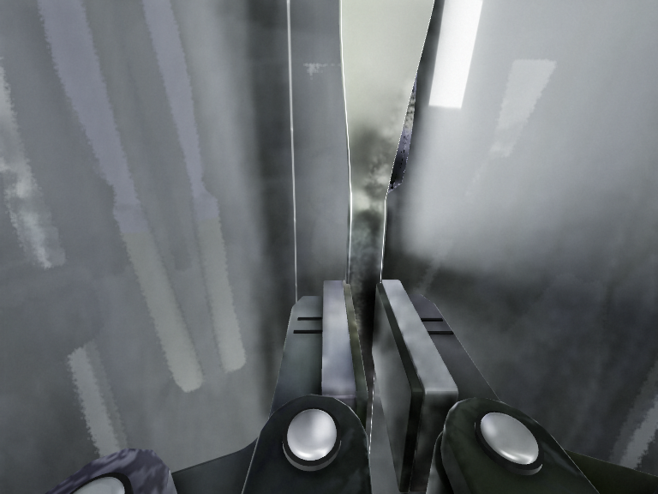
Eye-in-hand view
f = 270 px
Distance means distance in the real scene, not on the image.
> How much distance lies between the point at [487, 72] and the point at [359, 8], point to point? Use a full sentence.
The distance of the point at [487, 72] from the point at [359, 8] is about 4.8 cm.
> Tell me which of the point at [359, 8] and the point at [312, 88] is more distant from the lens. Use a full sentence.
Of the two, the point at [359, 8] and the point at [312, 88], the farther is the point at [312, 88].
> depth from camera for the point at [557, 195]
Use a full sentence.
The estimated depth of the point at [557, 195] from the camera is 7.1 cm.
